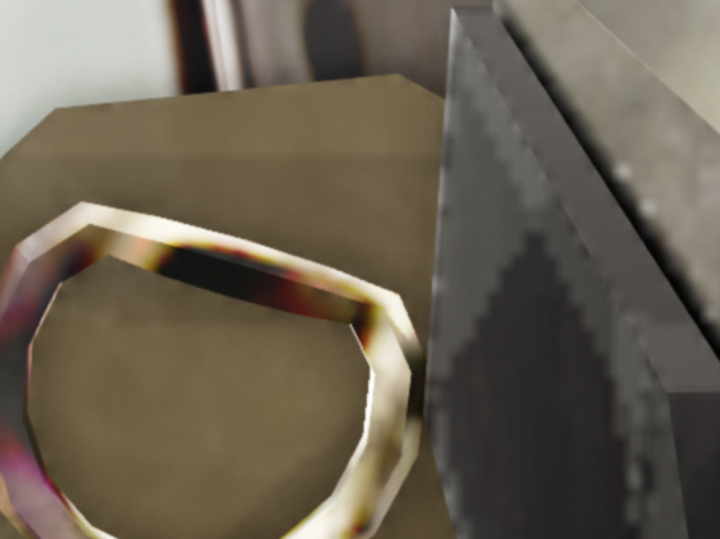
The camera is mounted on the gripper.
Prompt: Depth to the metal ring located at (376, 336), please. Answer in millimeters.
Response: 82 millimeters

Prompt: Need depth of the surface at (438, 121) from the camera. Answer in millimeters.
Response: 127 millimeters

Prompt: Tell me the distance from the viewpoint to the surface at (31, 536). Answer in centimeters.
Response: 8.2 centimeters

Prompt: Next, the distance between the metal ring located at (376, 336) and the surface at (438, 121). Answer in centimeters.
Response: 4.9 centimeters

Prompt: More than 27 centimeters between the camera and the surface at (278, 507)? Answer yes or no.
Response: no

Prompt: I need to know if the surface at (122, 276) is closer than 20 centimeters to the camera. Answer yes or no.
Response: yes

